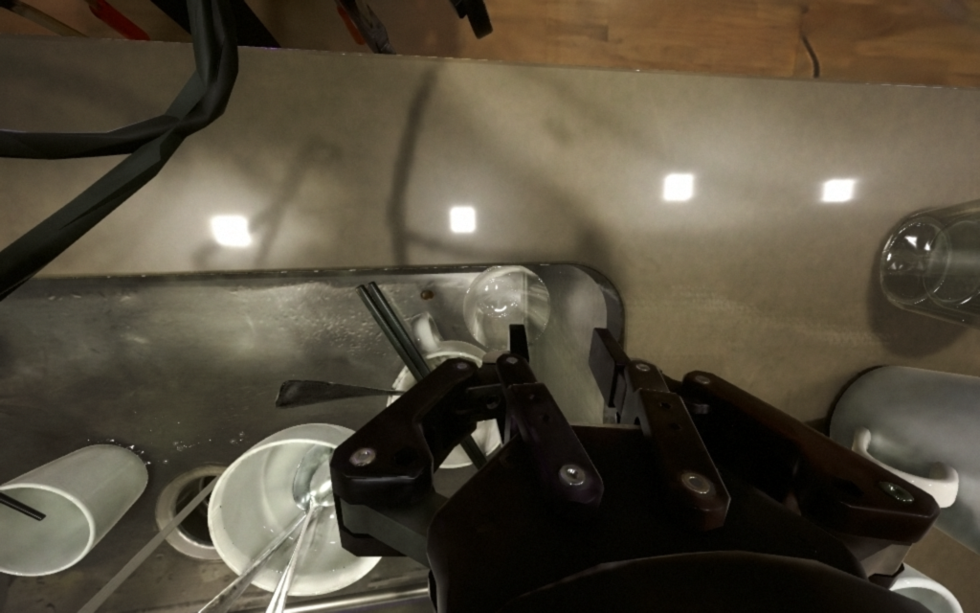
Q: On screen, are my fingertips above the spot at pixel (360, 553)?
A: Yes.
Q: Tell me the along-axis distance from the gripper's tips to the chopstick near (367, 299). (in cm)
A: Approximately 9cm.
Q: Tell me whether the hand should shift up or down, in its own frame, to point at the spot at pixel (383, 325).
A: You'd move down.
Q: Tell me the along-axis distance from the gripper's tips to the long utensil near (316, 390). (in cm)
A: Approximately 4cm.
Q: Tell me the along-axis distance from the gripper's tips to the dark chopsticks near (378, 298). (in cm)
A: Approximately 9cm.
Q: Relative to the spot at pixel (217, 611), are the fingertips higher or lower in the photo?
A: In the photo, the fingertips appear higher than the spot at pixel (217, 611).
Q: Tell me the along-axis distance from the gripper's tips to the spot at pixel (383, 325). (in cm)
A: Approximately 8cm.
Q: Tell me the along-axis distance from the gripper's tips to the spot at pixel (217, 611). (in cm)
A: Approximately 2cm.
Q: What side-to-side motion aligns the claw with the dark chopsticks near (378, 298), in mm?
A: 126mm left, roughly.
